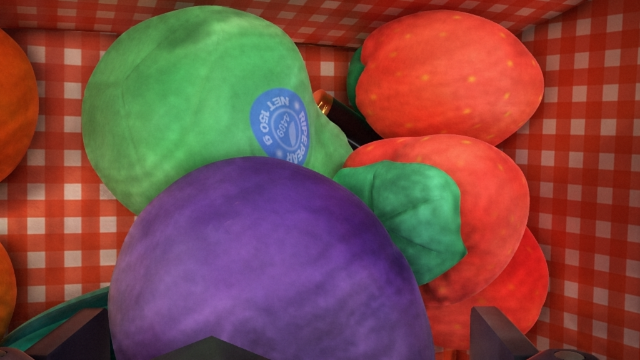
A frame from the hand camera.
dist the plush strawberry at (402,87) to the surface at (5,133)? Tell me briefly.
approx 10.9 cm

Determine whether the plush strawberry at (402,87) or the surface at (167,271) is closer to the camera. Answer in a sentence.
The surface at (167,271) is closest.

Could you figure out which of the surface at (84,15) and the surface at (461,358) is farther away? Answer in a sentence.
The surface at (461,358) is farther.

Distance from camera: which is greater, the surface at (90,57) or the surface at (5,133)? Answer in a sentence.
The surface at (90,57) is the more distant one.

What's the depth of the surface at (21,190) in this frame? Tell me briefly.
20.8 cm or so.

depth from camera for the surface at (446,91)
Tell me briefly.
Depth: 19.2 cm.

